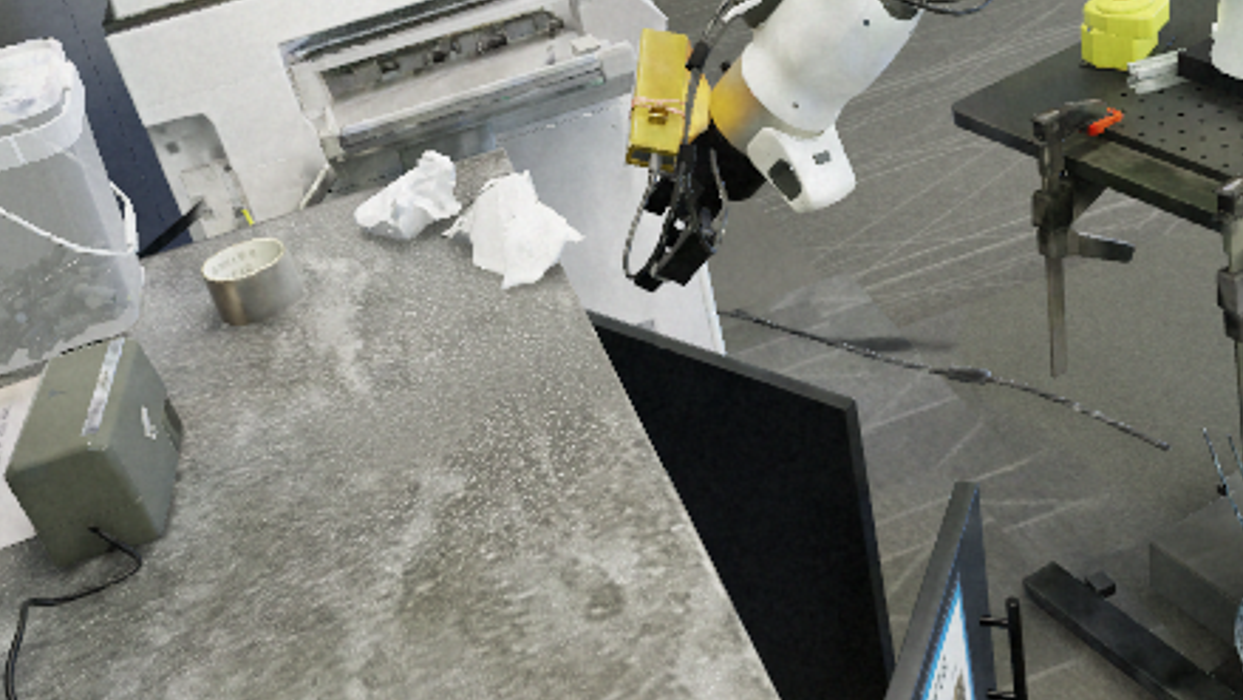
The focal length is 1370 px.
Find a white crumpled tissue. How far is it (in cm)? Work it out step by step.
Pixel: (513, 245)
Endpoints: (476, 264), (542, 204)
Size in pixels = √((542 − 476)² + (264 − 204)²) = 89 px
Actual size ≈ 8.7 cm
Depth = focal length × actual size ÷ size in pixels = 1370 × 8.7 ÷ 89 = 133.9 cm
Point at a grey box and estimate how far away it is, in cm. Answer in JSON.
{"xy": [103, 395], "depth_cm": 103.6}
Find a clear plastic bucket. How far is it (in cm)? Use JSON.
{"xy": [18, 284], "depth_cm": 126.7}
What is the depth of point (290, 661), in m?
0.897
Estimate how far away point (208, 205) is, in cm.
182.1
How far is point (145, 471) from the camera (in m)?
1.044
